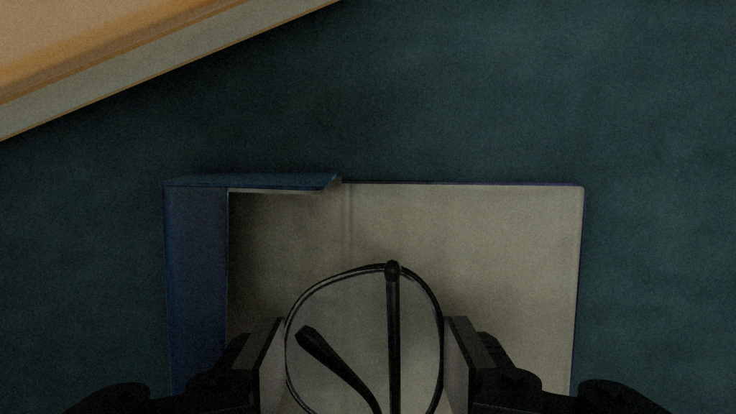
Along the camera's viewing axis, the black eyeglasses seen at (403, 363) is 15cm out.
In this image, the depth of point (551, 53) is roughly 17cm.
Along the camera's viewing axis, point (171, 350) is 15cm out.
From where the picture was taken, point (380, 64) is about 17cm away.
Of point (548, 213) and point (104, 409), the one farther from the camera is point (548, 213).
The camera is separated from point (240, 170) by 18cm.
